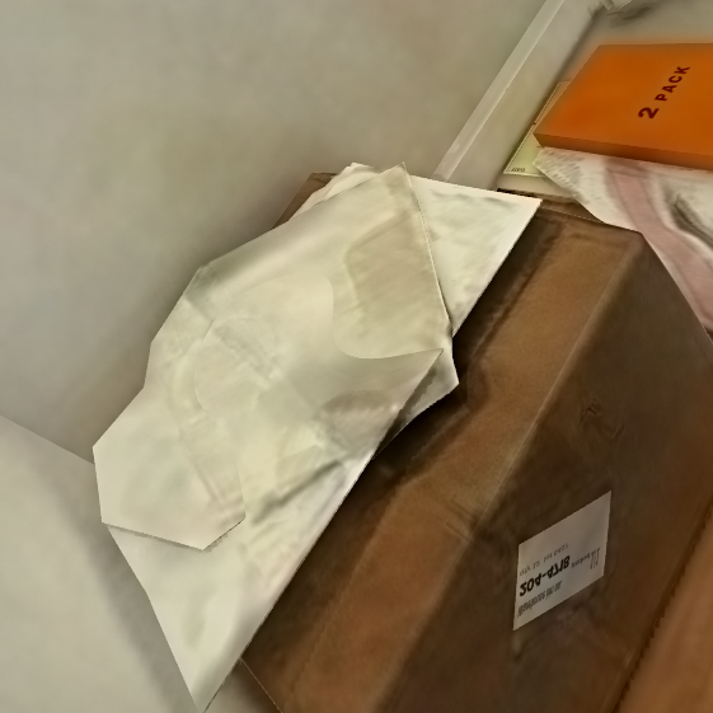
Work out how far the orange small box at [650, 87] is from the camera's viewpoint. -> 445 mm
What's the depth of point [585, 392] in this frame? -> 251 mm
How much distance lies between the orange small box at [650, 87] and the white paper at [298, 465], point to point? -> 379 mm
Give an estimate of the distance between point [304, 45] and the crumpled envelope at [186, 467]. -> 276 mm
Estimate depth: the white paper at [298, 465]. -> 252 mm
Guess how far the crumpled envelope at [186, 467] is from the lens. -> 276 mm
Can you estimate how far point [478, 416] is from point [411, 623]? -> 71 mm
